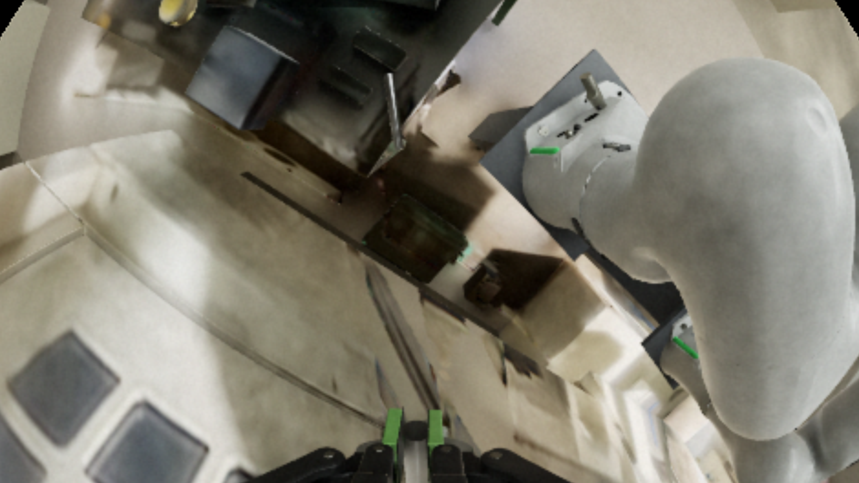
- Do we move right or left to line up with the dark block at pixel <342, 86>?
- left
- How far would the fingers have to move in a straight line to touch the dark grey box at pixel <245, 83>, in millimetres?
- approximately 448 millimetres
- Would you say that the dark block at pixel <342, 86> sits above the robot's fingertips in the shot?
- yes
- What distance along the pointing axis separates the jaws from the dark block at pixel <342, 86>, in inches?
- approximately 10.0 inches
